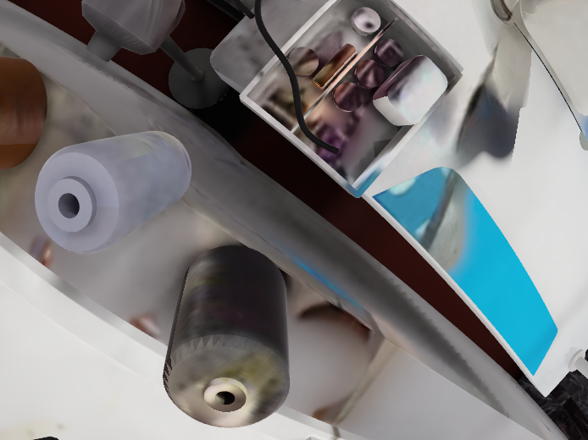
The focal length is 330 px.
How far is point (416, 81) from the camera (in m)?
0.183
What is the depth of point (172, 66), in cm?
85.7
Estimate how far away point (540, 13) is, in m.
0.156
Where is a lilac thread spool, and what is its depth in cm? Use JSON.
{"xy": [104, 177], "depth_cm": 10.2}
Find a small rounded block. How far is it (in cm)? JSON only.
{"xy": [408, 107], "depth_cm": 18.9}
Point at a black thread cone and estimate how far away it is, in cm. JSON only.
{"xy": [245, 367], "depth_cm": 13.7}
